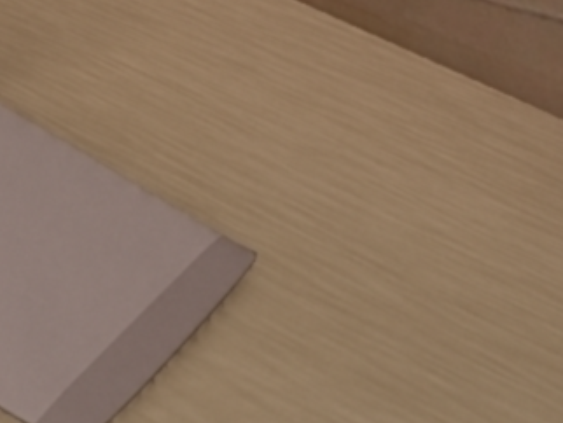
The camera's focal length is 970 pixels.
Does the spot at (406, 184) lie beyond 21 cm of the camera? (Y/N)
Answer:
Y
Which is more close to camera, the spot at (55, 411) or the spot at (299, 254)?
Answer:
the spot at (55, 411)
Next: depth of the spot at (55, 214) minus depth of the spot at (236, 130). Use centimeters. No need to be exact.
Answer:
approximately -6 cm
